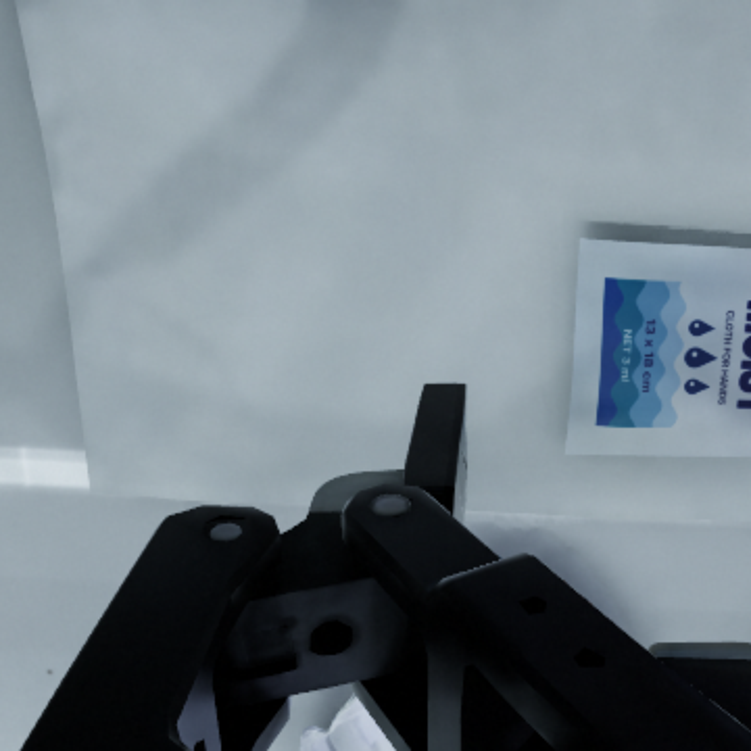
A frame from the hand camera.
Would moving the gripper 0.9 inches in its pointing direction leave it still before the moist wipe packet @ (637, 372)?
Answer:
yes
